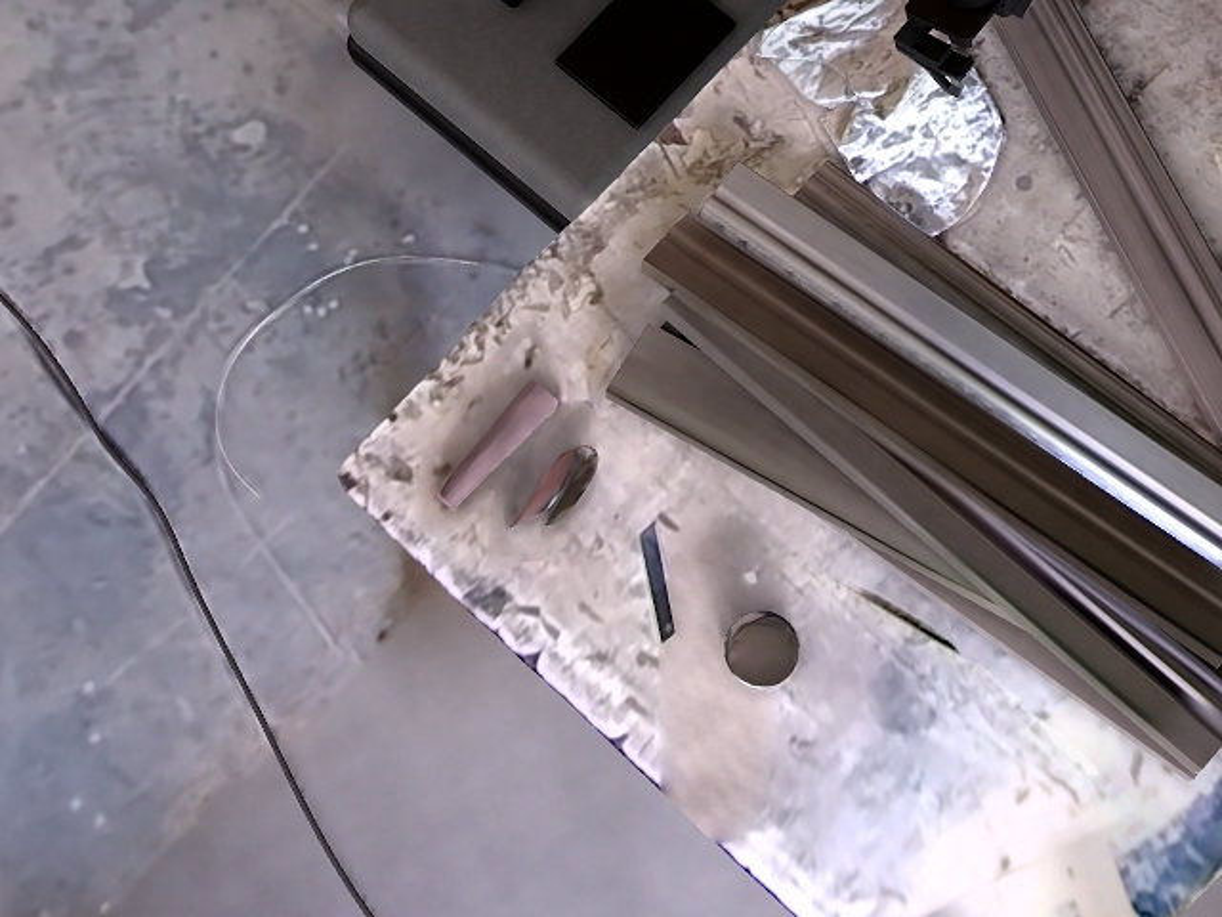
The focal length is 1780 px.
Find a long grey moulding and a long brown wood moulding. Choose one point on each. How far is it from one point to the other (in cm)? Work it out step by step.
Long grey moulding: pixel (1161, 501), depth ≈ 150.0 cm
Long brown wood moulding: pixel (1108, 140), depth ≈ 160.5 cm
Difference across the image ≈ 32.3 cm
Depth difference = 160.5 - 150.0 = 10.5 cm
Total distance = √(difference across the image² + depth difference²) = √(32.3² + 10.5²) = 34.0 cm
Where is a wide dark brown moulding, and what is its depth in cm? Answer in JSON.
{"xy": [829, 337], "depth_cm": 154.1}
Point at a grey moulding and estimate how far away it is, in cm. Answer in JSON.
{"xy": [730, 419], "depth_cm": 153.9}
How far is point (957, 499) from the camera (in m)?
1.495
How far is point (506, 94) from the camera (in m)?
2.359
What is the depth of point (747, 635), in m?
1.534
